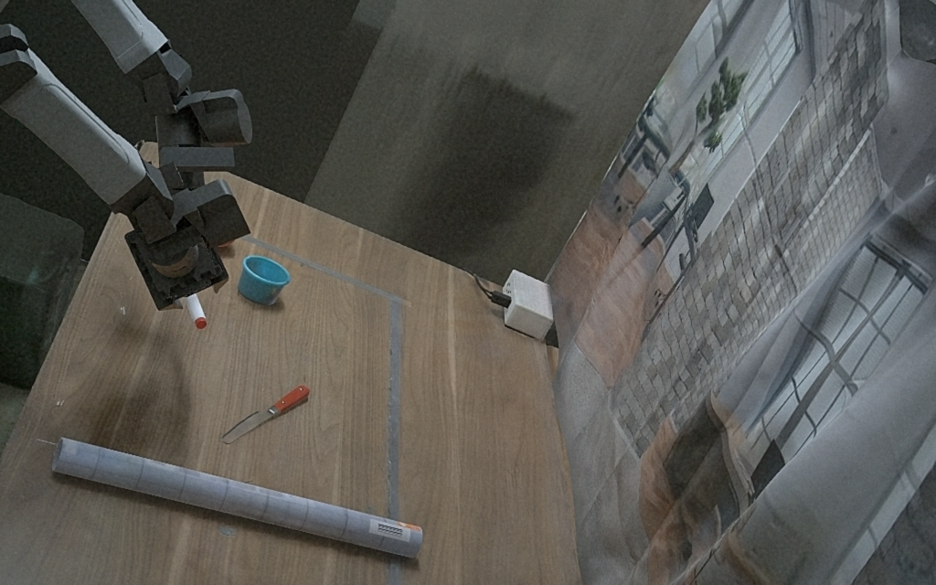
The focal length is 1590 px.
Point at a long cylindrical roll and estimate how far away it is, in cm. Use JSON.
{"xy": [214, 488], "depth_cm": 183.7}
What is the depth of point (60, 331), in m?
2.04
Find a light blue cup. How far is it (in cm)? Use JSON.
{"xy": [271, 277], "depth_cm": 238.5}
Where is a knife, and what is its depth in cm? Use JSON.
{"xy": [226, 438], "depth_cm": 199.8}
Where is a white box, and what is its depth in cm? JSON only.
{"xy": [526, 303], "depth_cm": 265.9}
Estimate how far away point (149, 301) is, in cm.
220.8
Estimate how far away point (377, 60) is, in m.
3.82
